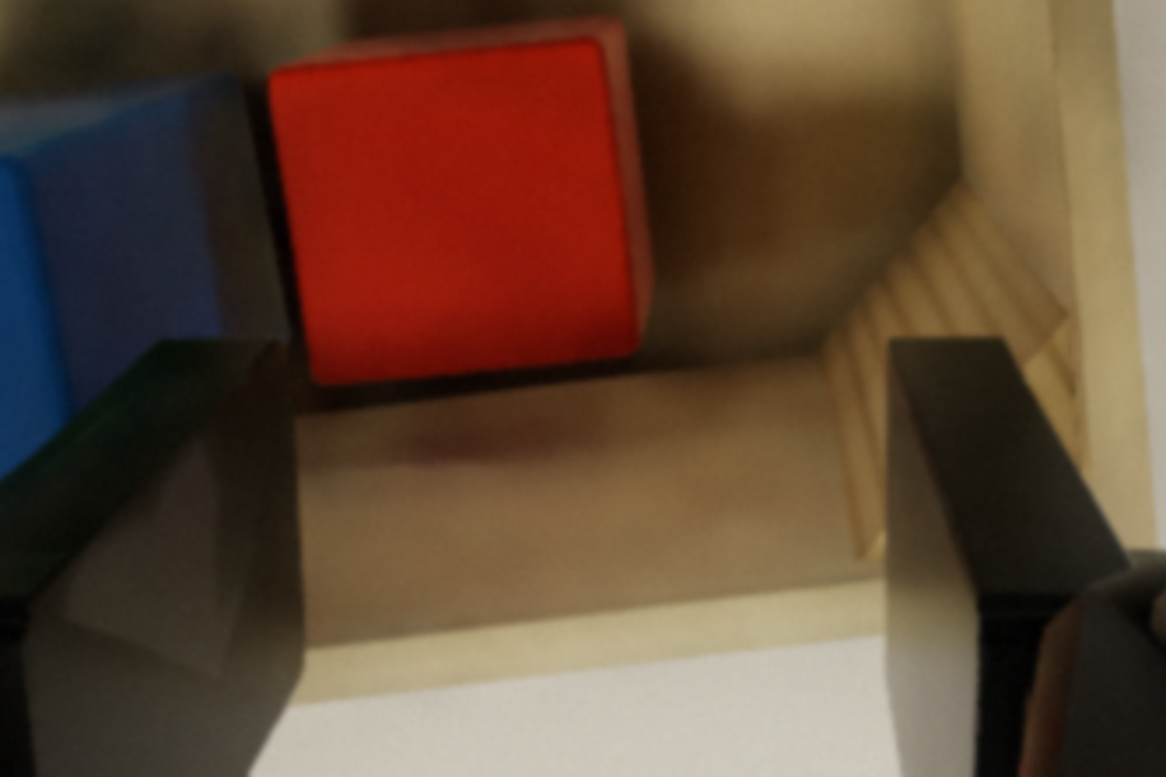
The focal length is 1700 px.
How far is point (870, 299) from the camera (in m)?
0.178
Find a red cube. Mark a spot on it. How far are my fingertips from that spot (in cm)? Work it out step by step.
Where the fingertips would meet: pixel (590, 486), depth ≈ 10.3 cm
Red cube: pixel (460, 232), depth ≈ 15.0 cm
Ahead = object depth - fingertip depth = 15.0 - 10.3 = 4.7 cm
Right of the fingertips ≈ -1.6 cm
Down from the fingertips ≈ -1.5 cm
Total distance = √(ahead² + right² + down²) = √(4.7² + (-1.6)² + (-1.5)²) = 5.2 cm
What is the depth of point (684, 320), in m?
0.182
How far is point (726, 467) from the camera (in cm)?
15.1
